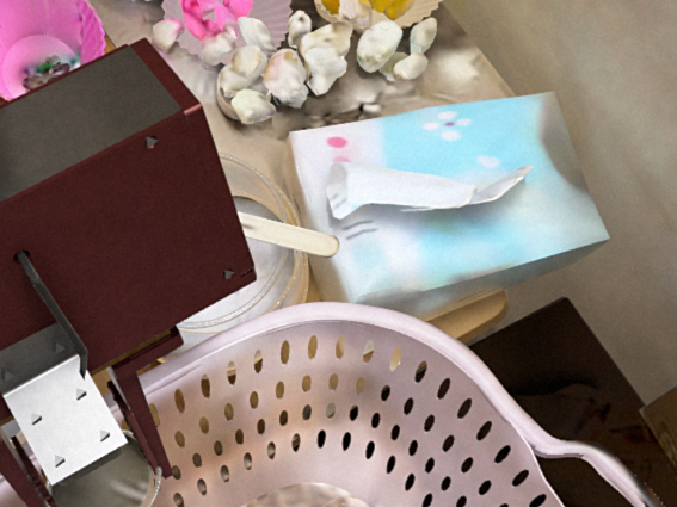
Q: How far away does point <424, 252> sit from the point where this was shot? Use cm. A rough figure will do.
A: ~65 cm
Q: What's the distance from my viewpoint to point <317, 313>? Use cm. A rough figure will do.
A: ~58 cm
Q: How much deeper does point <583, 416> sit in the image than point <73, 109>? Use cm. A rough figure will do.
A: ~32 cm
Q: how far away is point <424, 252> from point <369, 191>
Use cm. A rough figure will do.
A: ~4 cm
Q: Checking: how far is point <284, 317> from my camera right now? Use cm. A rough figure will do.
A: ~58 cm
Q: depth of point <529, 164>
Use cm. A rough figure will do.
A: ~68 cm
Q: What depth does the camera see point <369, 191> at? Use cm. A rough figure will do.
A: ~63 cm
